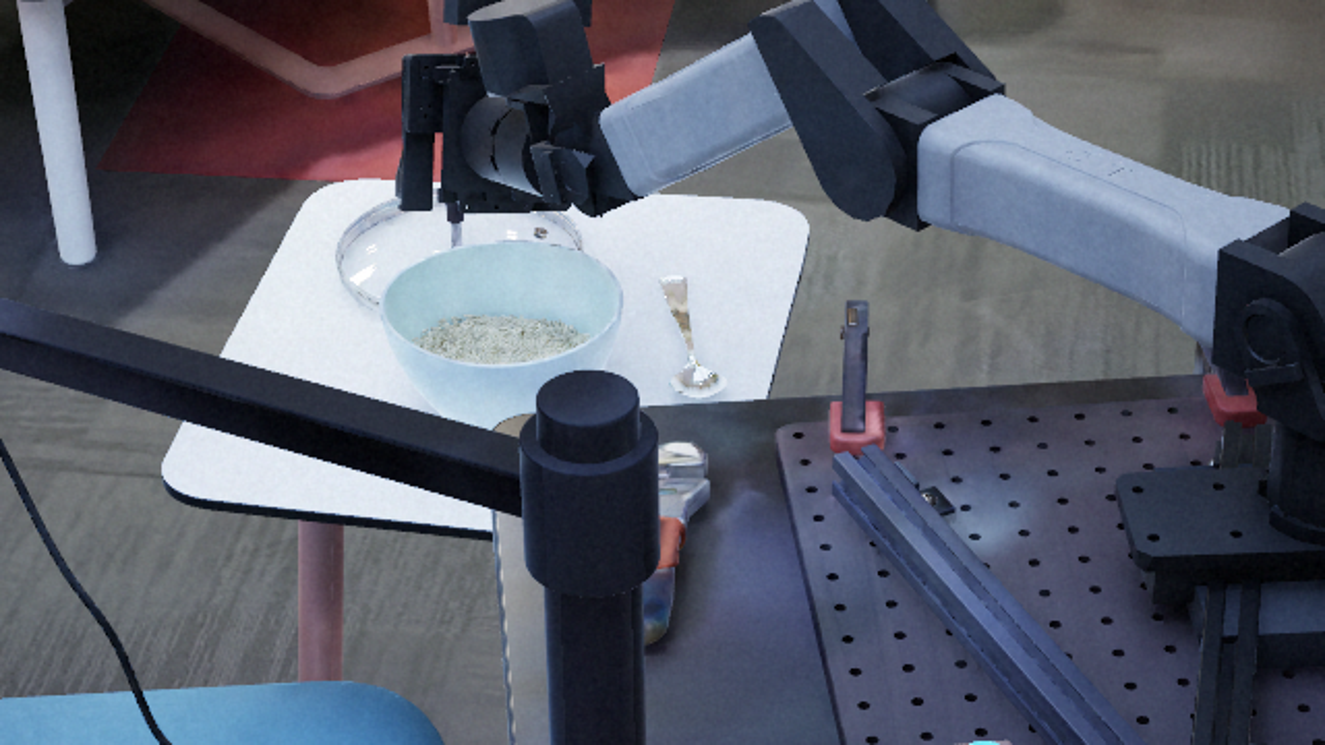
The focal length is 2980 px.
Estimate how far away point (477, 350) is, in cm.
188.4
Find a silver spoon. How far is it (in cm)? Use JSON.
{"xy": [700, 381], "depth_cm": 189.9}
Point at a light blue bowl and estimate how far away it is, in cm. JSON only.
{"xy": [568, 294], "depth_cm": 190.3}
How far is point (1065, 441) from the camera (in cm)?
157.6
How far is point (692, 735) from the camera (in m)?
1.396
